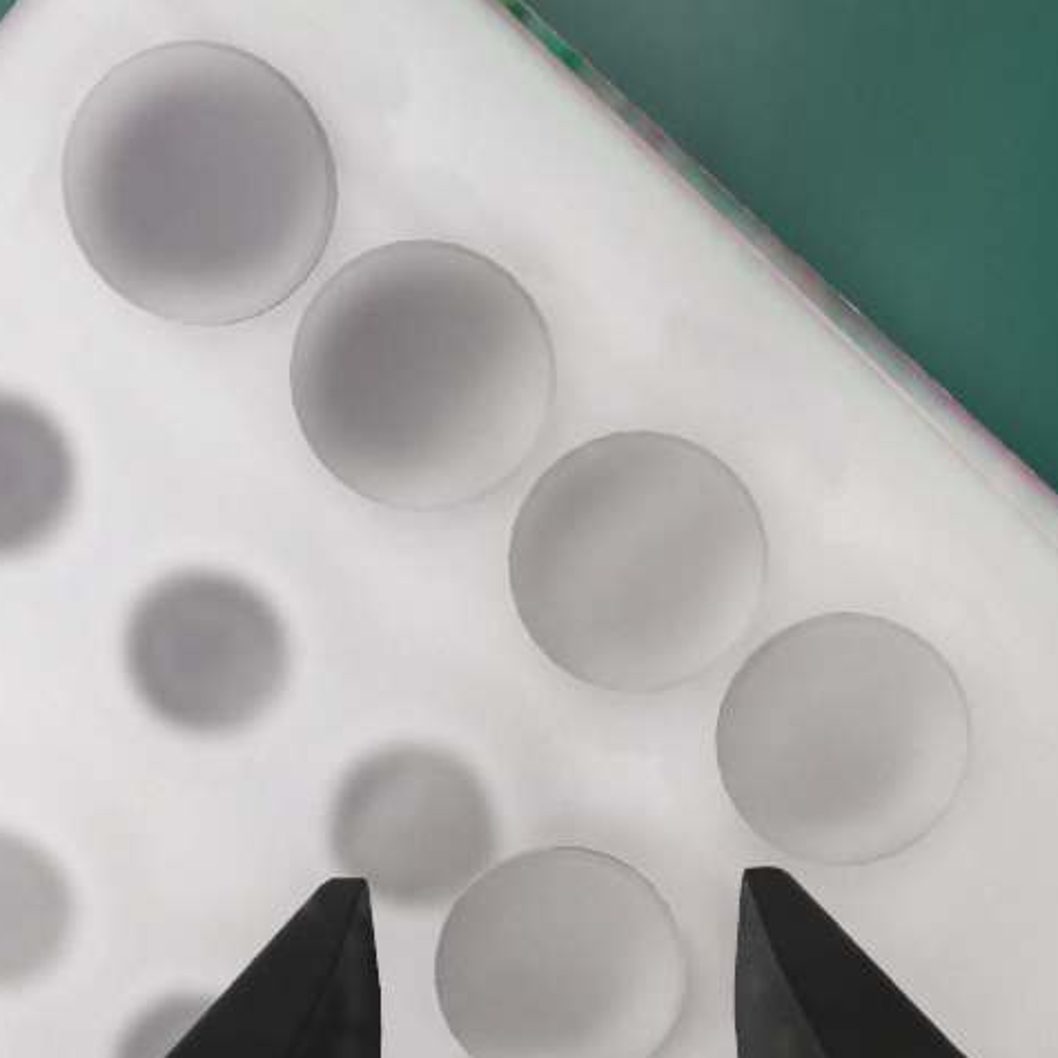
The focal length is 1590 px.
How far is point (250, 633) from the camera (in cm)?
12.3
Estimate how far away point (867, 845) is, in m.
0.12
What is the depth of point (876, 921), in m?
0.13
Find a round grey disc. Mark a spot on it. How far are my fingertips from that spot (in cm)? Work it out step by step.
Where the fingertips would meet: pixel (556, 935), depth ≈ 11.8 cm
Round grey disc: pixel (515, 952), depth ≈ 12.5 cm
Ahead = object depth − fingertip depth = 12.5 − 11.8 = 0.7 cm
Right of the fingertips ≈ -0.3 cm
Down from the fingertips ≈ 0.2 cm
Total distance = √(ahead² + right² + down²) = √(0.7² + (-0.3)² + 0.2²) = 0.8 cm
